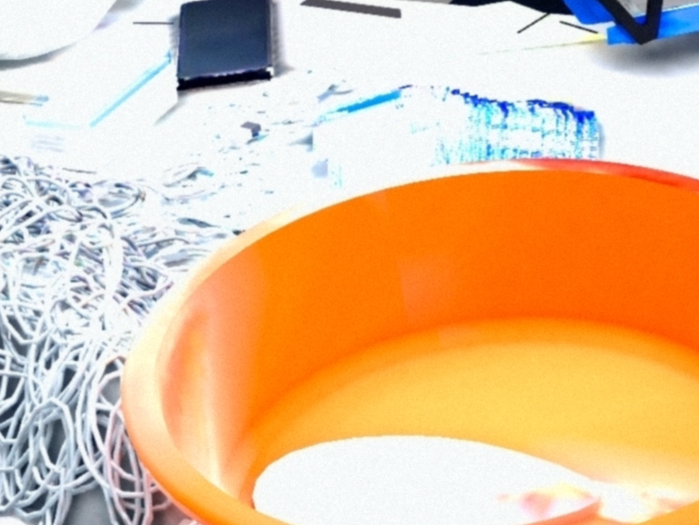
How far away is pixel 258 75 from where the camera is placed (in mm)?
1380

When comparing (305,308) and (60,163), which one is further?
(60,163)

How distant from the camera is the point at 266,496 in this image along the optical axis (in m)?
0.89

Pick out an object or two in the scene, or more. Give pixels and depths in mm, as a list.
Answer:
- blue carton (506,148): 1185 mm

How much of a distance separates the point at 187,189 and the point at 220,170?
30 mm

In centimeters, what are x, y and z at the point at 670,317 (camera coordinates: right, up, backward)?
(17.4, -3.0, -95.7)

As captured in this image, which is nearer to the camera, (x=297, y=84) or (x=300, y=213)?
(x=300, y=213)

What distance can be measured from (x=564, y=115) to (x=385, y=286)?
0.30 m

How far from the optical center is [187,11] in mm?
1500

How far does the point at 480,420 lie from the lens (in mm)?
944

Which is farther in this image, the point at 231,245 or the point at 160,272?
the point at 160,272

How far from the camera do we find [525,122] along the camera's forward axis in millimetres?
1220

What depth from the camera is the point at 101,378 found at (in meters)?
0.93

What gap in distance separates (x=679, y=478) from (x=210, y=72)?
2.054ft

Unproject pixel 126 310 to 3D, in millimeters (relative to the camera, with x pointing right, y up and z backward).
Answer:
(-118, -25, -940)

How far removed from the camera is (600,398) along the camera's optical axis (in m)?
0.95

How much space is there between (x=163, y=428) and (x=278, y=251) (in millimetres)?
176

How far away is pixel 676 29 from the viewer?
1.28 m
